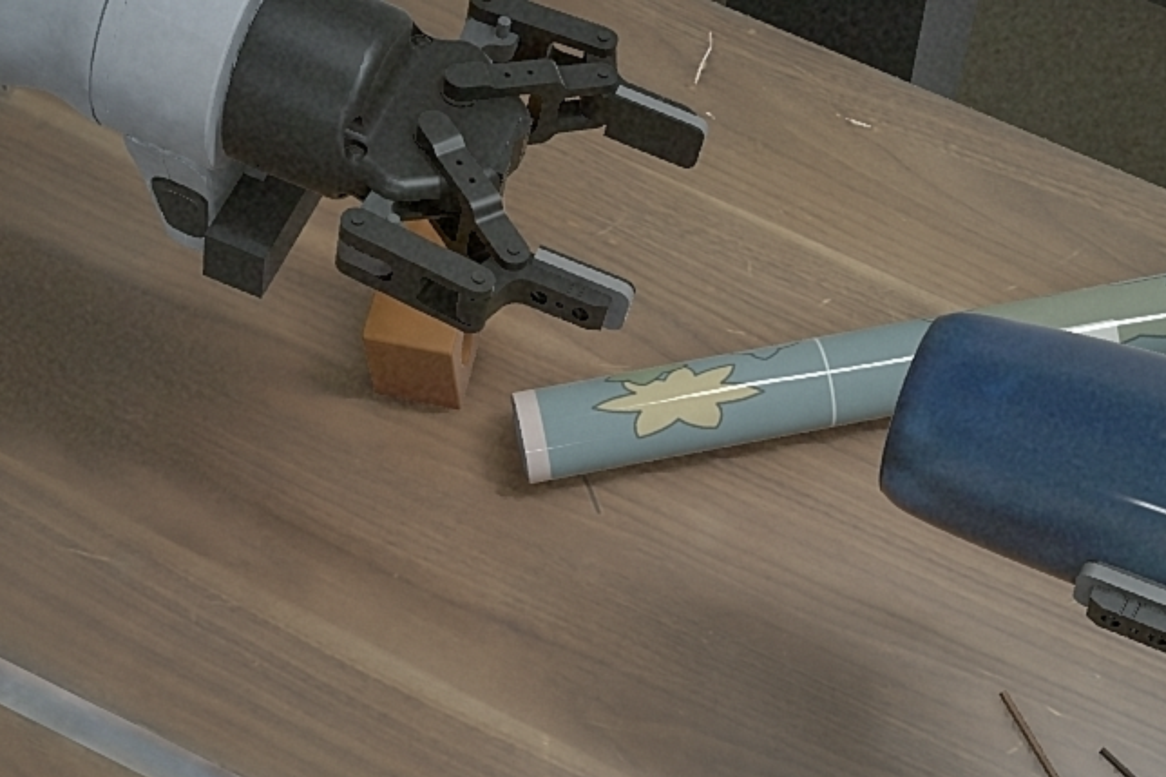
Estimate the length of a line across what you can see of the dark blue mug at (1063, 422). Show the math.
Actual span: about 7.8 cm
Edges: (1017, 562), (1092, 337)
Span in the image = sqrt((1092 - 1017)^2 + (562 - 337)^2) = 237 px
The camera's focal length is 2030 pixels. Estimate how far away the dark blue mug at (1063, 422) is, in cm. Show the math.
Depth = focal length * actual span / span in the image = 2030 * 7.8 / 237 = 66.8 cm
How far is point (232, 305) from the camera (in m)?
0.970
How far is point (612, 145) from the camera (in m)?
1.007
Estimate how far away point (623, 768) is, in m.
0.865
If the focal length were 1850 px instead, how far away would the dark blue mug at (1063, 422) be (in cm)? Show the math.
Depth = focal length * actual span / span in the image = 1850 * 7.8 / 237 = 60.9 cm
